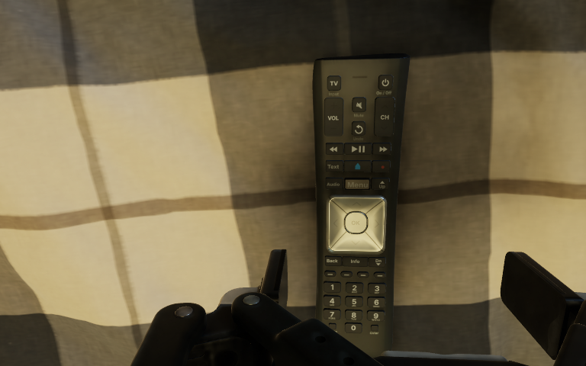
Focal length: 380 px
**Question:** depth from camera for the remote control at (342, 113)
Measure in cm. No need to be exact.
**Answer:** 20 cm.

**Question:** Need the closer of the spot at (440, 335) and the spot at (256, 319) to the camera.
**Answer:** The spot at (256, 319).

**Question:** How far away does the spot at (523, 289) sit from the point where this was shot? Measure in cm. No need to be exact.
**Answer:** 14 cm.

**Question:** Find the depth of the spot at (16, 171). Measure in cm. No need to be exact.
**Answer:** 22 cm.

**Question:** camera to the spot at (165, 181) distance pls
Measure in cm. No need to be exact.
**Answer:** 23 cm.

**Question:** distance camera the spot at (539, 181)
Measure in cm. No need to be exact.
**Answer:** 22 cm.

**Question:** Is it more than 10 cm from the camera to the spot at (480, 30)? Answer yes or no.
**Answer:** Yes.

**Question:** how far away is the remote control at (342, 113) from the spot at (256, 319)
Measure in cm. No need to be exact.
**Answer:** 13 cm.

